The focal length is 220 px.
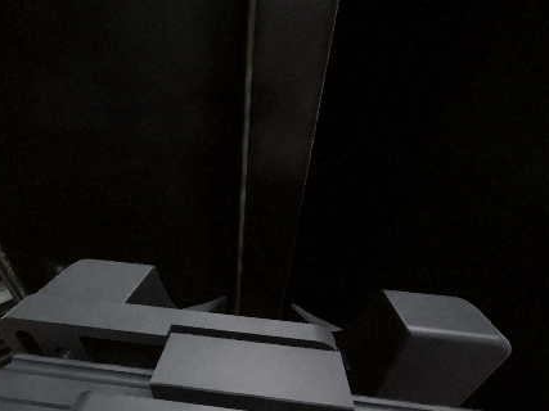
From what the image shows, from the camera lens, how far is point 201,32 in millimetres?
89

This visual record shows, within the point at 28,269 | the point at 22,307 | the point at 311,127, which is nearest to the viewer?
the point at 22,307

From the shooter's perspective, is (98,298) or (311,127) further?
(311,127)

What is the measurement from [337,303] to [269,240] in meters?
0.114

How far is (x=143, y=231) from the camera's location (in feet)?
0.416

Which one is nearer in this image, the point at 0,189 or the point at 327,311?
the point at 0,189

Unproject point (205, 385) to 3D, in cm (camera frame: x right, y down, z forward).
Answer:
(-1.0, 2.6, 3.0)

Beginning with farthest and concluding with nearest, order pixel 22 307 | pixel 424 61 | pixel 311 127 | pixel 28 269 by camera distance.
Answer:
pixel 28 269, pixel 424 61, pixel 311 127, pixel 22 307

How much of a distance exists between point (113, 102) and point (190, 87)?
0.121ft

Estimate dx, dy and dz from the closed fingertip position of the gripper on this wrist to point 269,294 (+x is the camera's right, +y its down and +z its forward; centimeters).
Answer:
(1.0, -2.9, -5.3)

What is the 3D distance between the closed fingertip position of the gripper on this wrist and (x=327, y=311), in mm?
60

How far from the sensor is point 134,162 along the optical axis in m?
0.108

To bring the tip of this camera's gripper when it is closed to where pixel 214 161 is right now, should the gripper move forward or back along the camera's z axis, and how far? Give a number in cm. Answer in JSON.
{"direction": "back", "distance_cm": 3.8}

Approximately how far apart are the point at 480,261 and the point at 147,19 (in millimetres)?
181

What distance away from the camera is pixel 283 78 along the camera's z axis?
0.200 ft

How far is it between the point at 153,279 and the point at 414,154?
12.3 cm

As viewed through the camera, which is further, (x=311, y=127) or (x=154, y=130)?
(x=154, y=130)

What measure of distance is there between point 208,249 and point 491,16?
165mm

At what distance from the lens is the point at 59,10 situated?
78 millimetres

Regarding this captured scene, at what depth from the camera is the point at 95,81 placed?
90 mm

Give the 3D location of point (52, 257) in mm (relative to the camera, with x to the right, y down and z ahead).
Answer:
(-144, 34, 126)

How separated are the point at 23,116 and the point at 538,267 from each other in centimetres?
23.6

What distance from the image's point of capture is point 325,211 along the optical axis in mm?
152

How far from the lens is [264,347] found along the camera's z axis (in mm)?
36

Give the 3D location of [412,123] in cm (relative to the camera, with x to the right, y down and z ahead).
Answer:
(6.4, -3.9, 11.1)

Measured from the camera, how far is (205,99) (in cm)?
10.1

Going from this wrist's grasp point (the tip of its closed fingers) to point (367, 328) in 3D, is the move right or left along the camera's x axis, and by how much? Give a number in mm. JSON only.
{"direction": "right", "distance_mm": 35}
